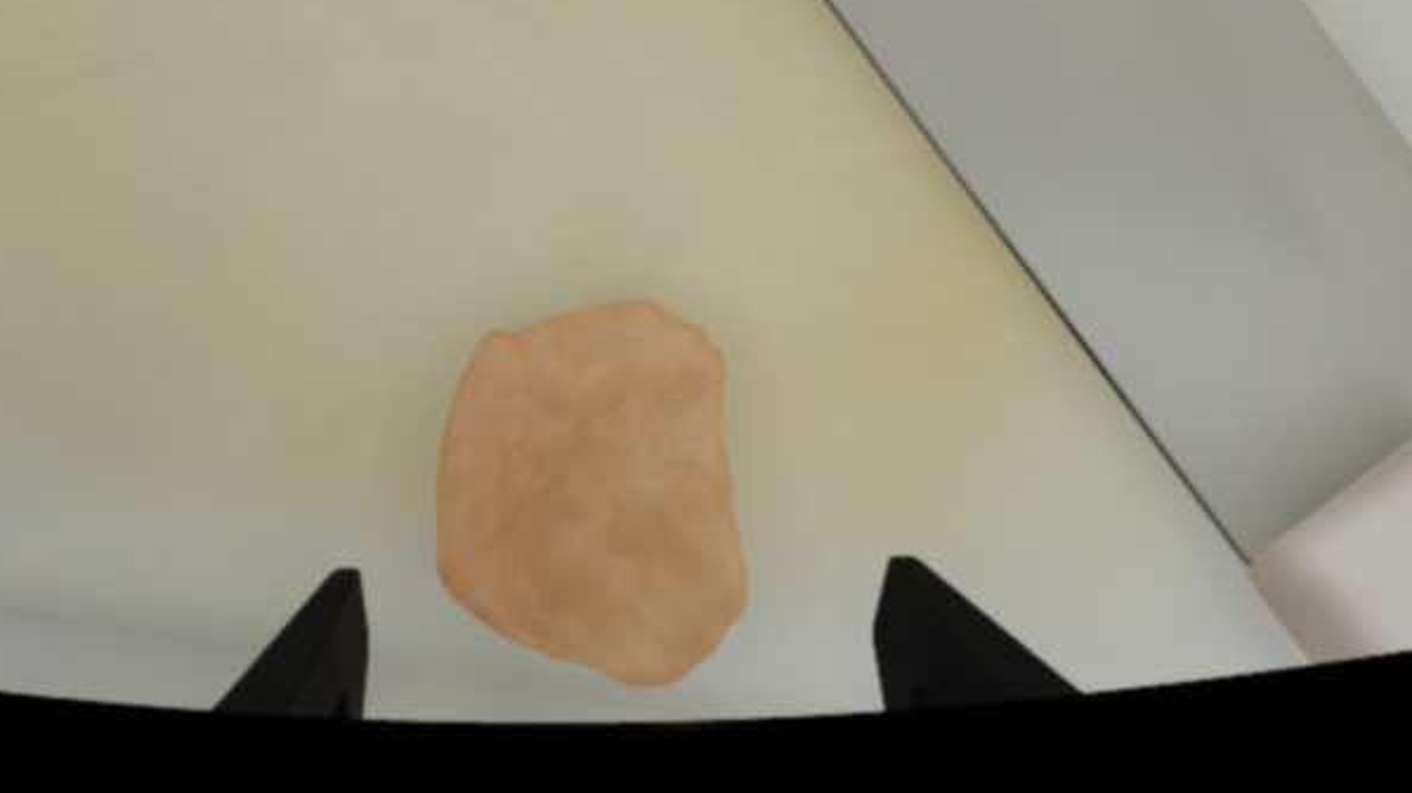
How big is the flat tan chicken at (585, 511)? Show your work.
Real span: about 4.8 cm
Edges: (565, 312), (602, 674)
Span in pixels = sqrt((602 - 565)^2 + (674 - 312)^2) = 364 px
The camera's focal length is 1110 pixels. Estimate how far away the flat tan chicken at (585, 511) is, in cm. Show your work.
Distance from the camera = focal length * real span / span in pixels = 1110 * 4.8 / 364 = 14.6 cm
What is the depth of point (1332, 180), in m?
0.151
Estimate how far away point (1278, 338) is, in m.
0.152
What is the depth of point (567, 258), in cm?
15.7
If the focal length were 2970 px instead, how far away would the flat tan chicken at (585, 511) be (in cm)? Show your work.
Distance from the camera = focal length * real span / span in pixels = 2970 * 4.8 / 364 = 39.2 cm
